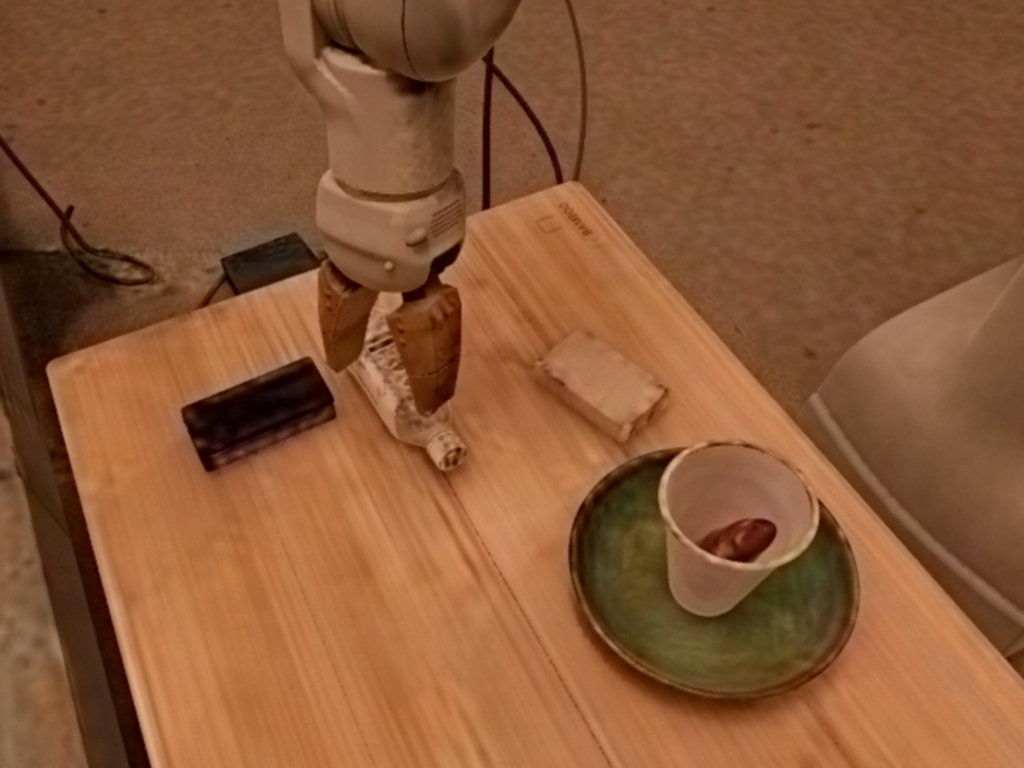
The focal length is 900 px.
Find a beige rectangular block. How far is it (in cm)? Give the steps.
Location: (631, 398)
Edge pixels: (553, 347), (650, 419)
Size in the image = √((650 - 553)² + (419 - 347)²) = 121 px
Physical size ≈ 11.0 cm
Distance from the camera = focal length × physical size / size in the image = 900 × 11.0 / 121 = 81.8 cm
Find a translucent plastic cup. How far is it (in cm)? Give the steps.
Location: (702, 486)
Edge pixels: (668, 561), (793, 461)
Size in the image = √((793 - 668)² + (561 - 461)²) = 160 px
Physical size ≈ 10.8 cm
Distance from the camera = focal length × physical size / size in the image = 900 × 10.8 / 160 = 60.8 cm
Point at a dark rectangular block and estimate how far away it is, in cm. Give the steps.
Location: (311, 405)
Edge pixels: (192, 441), (326, 384)
Size in the image = √((326 - 192)² + (441 - 384)²) = 146 px
Physical size ≈ 12.8 cm
Distance from the camera = focal length × physical size / size in the image = 900 × 12.8 / 146 = 78.9 cm
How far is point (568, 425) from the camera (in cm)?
80.0
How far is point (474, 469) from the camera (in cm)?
78.1
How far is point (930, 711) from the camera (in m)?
0.634
